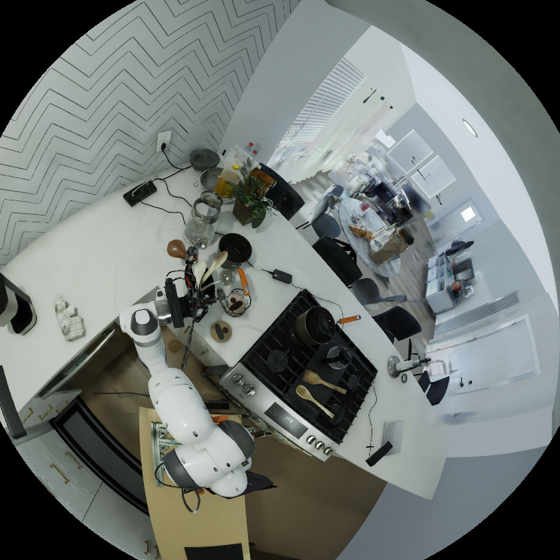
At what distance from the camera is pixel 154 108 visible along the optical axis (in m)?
0.659

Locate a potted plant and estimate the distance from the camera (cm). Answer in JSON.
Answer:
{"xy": [253, 203], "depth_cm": 108.2}

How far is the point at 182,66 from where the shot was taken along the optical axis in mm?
548

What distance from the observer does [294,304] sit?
1166 mm

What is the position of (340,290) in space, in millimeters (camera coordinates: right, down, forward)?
(405, 71, 1417)

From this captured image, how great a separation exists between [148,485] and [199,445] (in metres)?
0.882

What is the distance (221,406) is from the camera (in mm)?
1447

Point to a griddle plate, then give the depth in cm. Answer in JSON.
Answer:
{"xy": [327, 374], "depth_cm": 108.0}

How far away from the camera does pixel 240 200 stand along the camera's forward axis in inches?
43.57

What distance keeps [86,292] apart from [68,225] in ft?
1.323

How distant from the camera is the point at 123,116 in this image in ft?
1.867

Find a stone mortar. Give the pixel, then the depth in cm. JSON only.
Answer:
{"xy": [209, 160], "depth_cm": 123.7}

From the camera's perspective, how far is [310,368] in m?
1.046

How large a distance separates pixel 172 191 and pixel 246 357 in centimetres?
101.0

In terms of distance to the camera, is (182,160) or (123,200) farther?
(182,160)

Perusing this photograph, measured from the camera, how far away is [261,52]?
2.322 feet

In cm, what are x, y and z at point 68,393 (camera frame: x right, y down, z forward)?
(-130.7, 69.7, 74.0)

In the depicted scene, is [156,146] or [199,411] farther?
[156,146]

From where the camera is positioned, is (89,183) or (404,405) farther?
(404,405)

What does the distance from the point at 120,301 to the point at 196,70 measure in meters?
1.113
